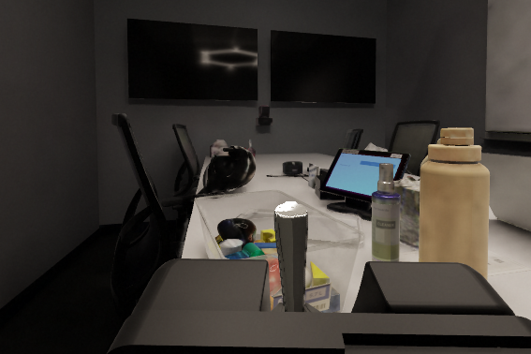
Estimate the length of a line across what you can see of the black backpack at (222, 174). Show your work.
Real size ≈ 15.7 cm
Edges: (213, 154), (229, 190)
Apparent size = √((229 - 213)² + (190 - 154)²) = 39 px
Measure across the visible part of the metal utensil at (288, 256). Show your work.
Real size ≈ 1.5 cm
Edges: (278, 256), (306, 256)
Apparent size = 306 - 278 = 28 px
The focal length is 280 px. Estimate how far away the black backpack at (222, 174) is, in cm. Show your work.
Distance = focal length · real size / apparent size = 280 · 15.7 / 39 = 112.7 cm
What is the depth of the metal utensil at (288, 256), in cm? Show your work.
Distance = focal length · real size / apparent size = 280 · 1.5 / 28 = 15.0 cm
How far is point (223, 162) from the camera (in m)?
1.131
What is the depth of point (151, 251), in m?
1.013
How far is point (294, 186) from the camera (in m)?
1.297
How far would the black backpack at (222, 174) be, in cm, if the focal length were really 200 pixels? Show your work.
Distance = focal length · real size / apparent size = 200 · 15.7 / 39 = 80.5 cm
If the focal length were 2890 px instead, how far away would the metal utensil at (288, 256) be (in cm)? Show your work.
Distance = focal length · real size / apparent size = 2890 · 1.5 / 28 = 154.8 cm
